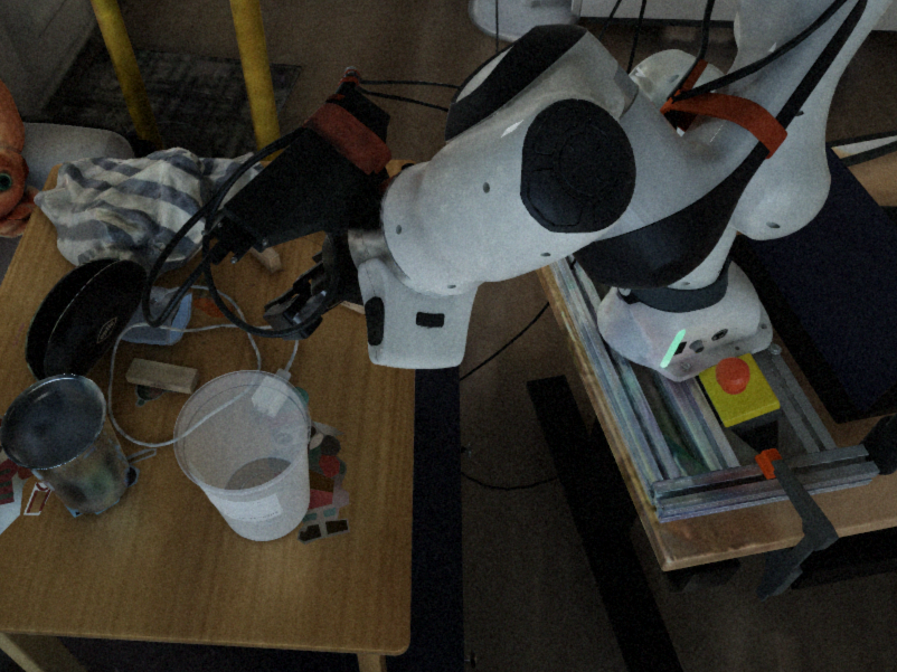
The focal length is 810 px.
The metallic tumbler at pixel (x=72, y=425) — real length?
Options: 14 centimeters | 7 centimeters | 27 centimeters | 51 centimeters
14 centimeters
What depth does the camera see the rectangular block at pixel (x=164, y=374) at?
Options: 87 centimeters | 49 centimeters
87 centimeters
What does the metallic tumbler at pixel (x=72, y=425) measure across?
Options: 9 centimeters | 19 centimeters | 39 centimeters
9 centimeters
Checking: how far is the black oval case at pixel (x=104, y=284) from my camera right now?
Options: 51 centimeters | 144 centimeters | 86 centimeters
86 centimeters
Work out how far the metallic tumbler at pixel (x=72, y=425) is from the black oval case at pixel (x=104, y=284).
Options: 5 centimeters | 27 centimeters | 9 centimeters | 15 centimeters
15 centimeters
